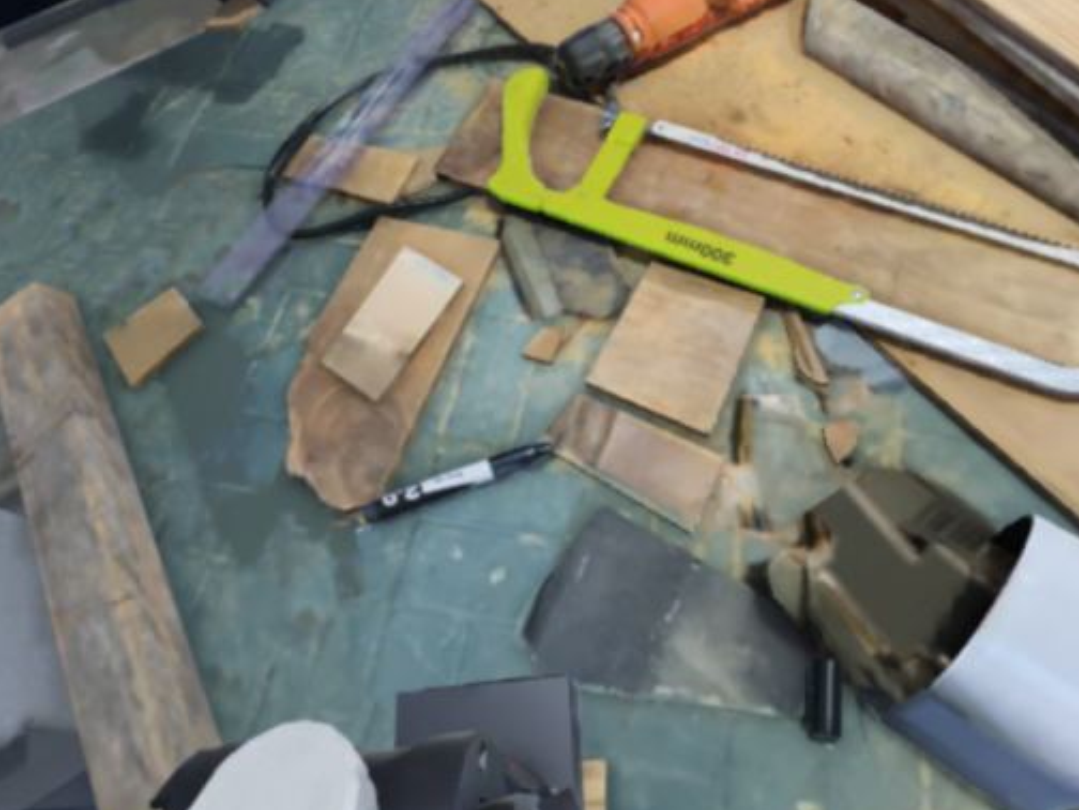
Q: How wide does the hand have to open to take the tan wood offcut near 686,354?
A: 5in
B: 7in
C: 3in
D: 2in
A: C: 3in
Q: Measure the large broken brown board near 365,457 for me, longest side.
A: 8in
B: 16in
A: A: 8in
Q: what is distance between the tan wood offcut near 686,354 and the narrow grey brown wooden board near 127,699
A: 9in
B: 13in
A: B: 13in
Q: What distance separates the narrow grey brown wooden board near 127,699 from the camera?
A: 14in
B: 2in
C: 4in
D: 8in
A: A: 14in
